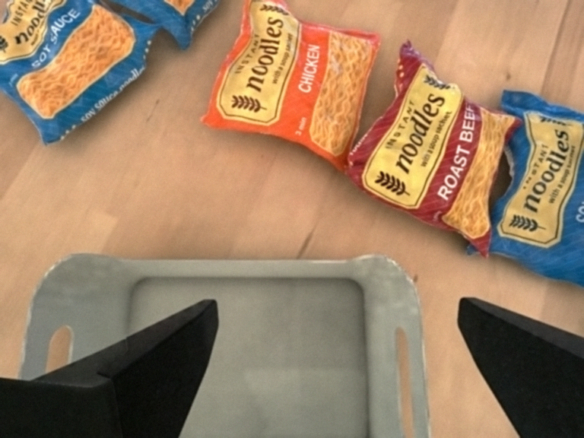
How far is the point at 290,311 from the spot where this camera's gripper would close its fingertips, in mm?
135

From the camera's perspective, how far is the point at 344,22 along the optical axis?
29.1cm

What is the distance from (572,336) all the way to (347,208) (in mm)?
188

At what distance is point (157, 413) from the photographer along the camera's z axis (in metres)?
0.072

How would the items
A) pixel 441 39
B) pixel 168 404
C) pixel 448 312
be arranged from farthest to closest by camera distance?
pixel 441 39 > pixel 448 312 > pixel 168 404

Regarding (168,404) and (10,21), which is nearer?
(168,404)

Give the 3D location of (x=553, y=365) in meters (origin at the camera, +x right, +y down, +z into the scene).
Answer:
(0.056, 0.031, 0.068)

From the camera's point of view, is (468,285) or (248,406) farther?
(468,285)

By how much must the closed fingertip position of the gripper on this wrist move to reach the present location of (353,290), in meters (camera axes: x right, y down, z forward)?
(0.032, 0.021, 0.132)

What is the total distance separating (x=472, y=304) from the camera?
0.316 ft

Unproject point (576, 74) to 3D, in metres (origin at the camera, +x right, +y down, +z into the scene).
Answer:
(0.252, -0.128, 0.282)

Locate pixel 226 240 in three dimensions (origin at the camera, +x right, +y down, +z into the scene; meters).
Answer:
(-0.052, 0.017, 0.250)

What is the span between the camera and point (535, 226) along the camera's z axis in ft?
0.764

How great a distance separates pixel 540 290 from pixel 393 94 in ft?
0.639

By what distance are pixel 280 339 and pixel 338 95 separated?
186mm

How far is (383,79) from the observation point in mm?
280

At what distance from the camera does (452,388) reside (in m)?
0.230

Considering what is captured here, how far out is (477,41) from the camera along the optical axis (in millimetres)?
288

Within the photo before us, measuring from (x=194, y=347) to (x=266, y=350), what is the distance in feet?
0.509

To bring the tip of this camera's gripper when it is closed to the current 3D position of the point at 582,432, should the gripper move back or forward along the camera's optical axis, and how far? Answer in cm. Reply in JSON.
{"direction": "back", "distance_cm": 4.7}

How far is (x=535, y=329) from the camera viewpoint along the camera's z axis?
0.251 ft

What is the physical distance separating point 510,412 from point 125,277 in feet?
0.731

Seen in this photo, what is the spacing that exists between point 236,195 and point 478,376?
8.90 inches

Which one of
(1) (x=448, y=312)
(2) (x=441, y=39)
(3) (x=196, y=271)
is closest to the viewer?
(3) (x=196, y=271)

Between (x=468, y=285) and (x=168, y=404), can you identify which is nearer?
(x=168, y=404)

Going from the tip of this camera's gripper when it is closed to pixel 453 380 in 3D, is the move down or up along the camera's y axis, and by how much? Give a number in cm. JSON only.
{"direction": "down", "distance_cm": 8.5}

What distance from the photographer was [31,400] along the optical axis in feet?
0.143
